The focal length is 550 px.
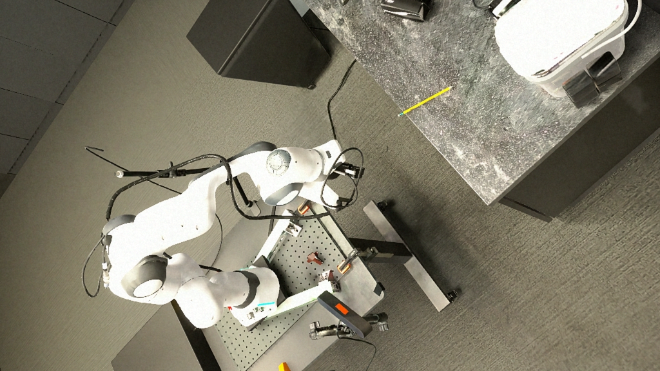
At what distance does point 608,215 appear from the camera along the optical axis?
83.03 inches

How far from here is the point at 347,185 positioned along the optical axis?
9.130 ft

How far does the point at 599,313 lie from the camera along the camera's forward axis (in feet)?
6.81

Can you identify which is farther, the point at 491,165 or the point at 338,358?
the point at 338,358

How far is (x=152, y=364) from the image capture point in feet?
6.96

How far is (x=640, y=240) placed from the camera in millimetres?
2037

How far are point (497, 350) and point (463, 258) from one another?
1.322ft

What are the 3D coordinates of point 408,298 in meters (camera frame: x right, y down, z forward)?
(0.361, 0.521, 2.512)

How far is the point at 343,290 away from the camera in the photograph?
5.922ft

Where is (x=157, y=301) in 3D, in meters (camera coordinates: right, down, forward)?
(-0.463, 0.313, 1.466)

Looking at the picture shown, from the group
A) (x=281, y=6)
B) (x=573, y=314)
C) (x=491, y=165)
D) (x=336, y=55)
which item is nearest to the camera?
(x=491, y=165)

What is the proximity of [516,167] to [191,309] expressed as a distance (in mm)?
984

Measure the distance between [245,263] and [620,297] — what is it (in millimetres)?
1412

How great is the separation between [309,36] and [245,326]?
4.946 feet

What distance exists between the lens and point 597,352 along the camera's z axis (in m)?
2.06

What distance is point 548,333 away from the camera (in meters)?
2.16

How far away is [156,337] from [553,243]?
1621mm

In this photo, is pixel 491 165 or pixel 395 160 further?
pixel 395 160

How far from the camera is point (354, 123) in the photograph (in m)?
2.81

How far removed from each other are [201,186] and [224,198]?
192.6 cm

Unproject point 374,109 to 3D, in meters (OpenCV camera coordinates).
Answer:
(0.223, -0.386, 2.759)

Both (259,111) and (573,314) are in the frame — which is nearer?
(573,314)

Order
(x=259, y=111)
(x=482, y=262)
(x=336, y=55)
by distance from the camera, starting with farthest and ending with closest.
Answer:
(x=259, y=111) → (x=336, y=55) → (x=482, y=262)
